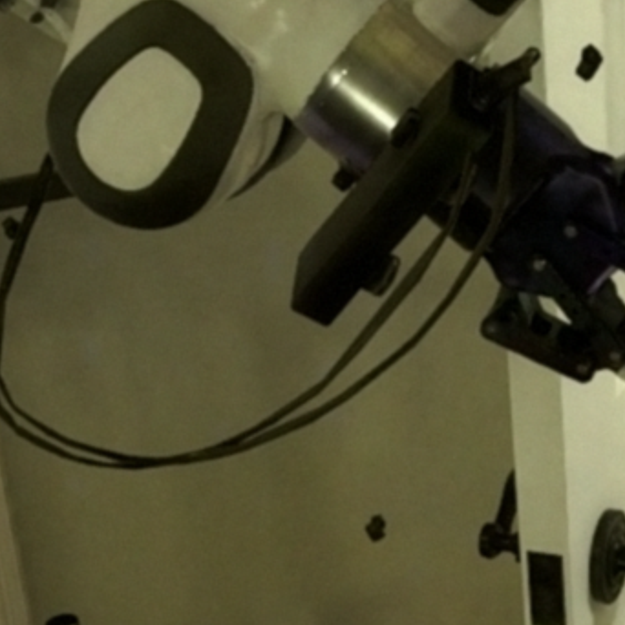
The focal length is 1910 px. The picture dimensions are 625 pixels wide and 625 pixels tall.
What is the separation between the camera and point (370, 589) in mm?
2259

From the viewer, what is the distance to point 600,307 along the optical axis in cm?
88.1

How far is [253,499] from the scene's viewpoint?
2.24 metres

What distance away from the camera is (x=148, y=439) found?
223.8 cm

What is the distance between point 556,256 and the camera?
0.87 meters

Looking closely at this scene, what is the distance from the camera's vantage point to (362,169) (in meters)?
0.86

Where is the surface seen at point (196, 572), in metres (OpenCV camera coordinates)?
(-0.140, 0.314, 2.294)

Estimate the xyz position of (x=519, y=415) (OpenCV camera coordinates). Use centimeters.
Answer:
(13.0, 6.5, 119.4)

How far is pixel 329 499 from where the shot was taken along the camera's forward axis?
7.298 ft

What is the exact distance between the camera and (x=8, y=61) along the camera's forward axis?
2096 mm

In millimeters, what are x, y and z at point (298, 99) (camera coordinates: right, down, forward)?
(-6, -95, 858)

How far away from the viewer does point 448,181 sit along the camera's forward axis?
2.557 ft
